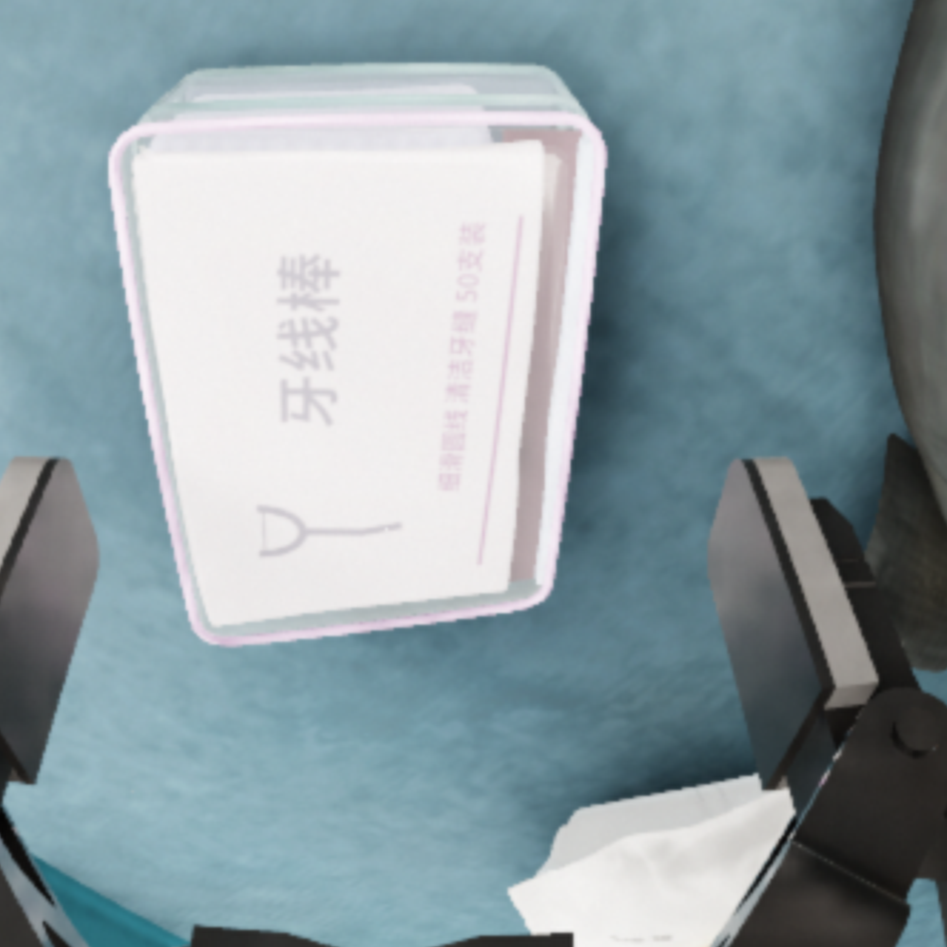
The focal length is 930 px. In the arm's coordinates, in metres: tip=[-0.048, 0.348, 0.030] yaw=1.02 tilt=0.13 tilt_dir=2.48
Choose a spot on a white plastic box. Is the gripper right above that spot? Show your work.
White plastic box: pixel (369, 201)
Going straight down, the gripper lands at: (400, 442)
Gap right in the image ≈ -0.003 m
Gap up in the image ≈ 0.036 m
Image right, in the arm's axes = (cos(yaw), sin(yaw)) = (cos(1.02), sin(1.02)) = (0.523, 0.852)
Image up, in the arm's axes = (-sin(yaw), cos(yaw)) = (-0.852, 0.523)
Move = gap right * image right + gap up * image up = -0.003 * (0.523, 0.852) + 0.036 * (-0.852, 0.523) = (-0.032, 0.016) m
Target = tip + move = (-0.048, 0.348) + (-0.032, 0.016) = (-0.080, 0.364) m
Distance to move = sqrt((-0.032)^2 + 0.016^2) = 0.036 m
Lined up (within 0.02 m)? 0.036 >= 0.02, so no
